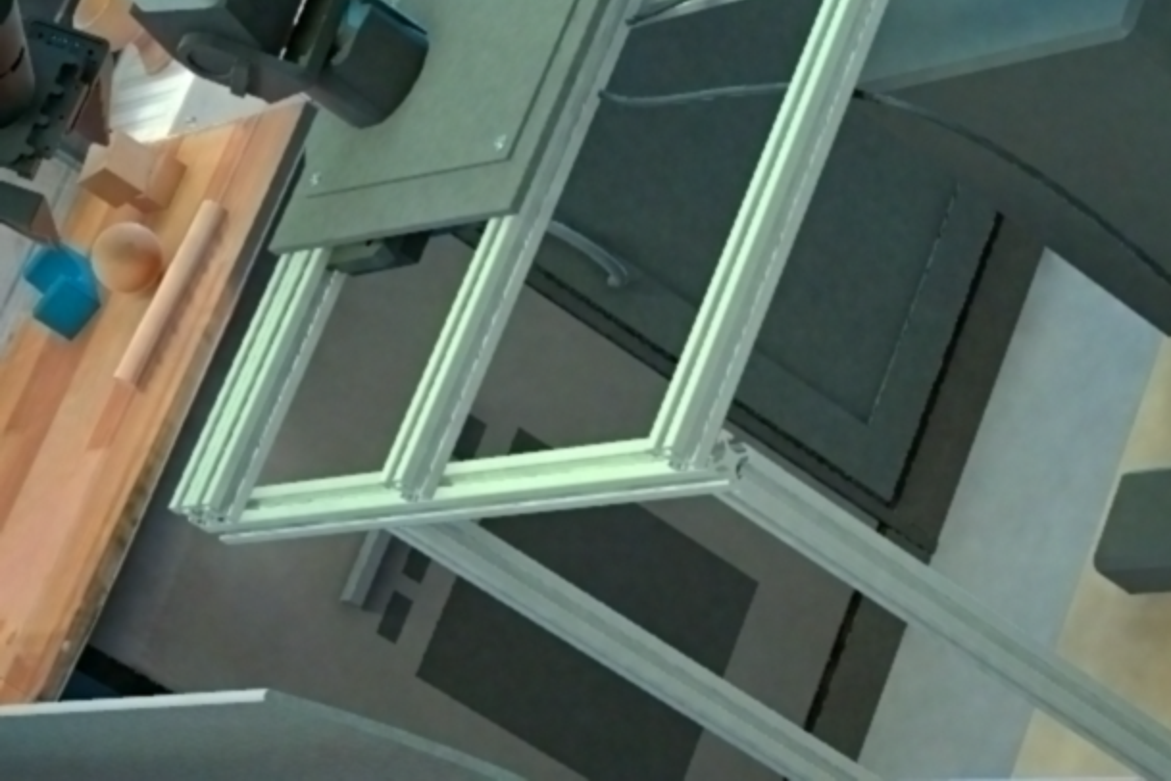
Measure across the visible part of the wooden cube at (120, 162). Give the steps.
True span ≈ 4.0 cm
Edges: (98, 196), (135, 140)
Span in the image = √((135 - 98)² + (196 - 140)²) = 67 px
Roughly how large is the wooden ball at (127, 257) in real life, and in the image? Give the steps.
True span ≈ 4.1 cm
Edges: (127, 223), (127, 294)
Span in the image = 294 - 223 = 71 px
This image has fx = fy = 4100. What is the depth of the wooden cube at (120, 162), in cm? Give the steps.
Depth = focal length · true span / span in the image = 4100 · 4.0 / 67 = 244.8 cm
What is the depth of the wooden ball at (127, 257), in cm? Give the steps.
Depth = focal length · true span / span in the image = 4100 · 4.1 / 71 = 236.8 cm
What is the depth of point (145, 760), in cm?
183.2
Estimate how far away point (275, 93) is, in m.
2.066
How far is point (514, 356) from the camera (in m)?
2.442
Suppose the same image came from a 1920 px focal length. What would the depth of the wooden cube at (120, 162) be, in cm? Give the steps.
Depth = focal length · true span / span in the image = 1920 · 4.0 / 67 = 114.6 cm
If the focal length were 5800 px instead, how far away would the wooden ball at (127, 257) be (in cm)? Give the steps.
Depth = focal length · true span / span in the image = 5800 · 4.1 / 71 = 334.9 cm
